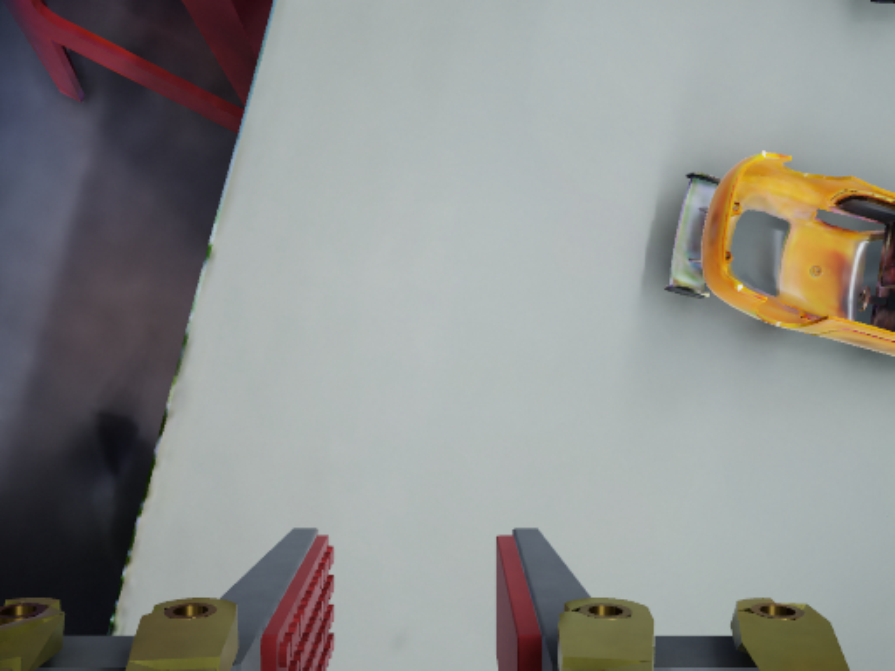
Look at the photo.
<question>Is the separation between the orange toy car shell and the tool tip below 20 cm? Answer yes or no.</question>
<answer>no</answer>
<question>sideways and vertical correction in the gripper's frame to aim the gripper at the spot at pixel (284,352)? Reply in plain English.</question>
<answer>Aligning the claw with the spot at pixel (284,352) in gripper coordinates takes 5.4 cm to the left and 3.3 cm up.</answer>
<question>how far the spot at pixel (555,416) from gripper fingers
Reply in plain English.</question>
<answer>The gap is 19.7 cm.</answer>
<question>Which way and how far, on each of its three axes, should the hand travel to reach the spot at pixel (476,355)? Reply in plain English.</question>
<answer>Approximately 1.6 cm to the right, 3.2 cm up and 19.6 cm forward.</answer>
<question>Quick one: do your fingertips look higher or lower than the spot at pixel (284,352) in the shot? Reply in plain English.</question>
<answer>In the shot, the fingertips appear lower than the spot at pixel (284,352).</answer>
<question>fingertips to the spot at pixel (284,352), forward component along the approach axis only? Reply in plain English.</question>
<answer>Something like 19.7 cm.</answer>
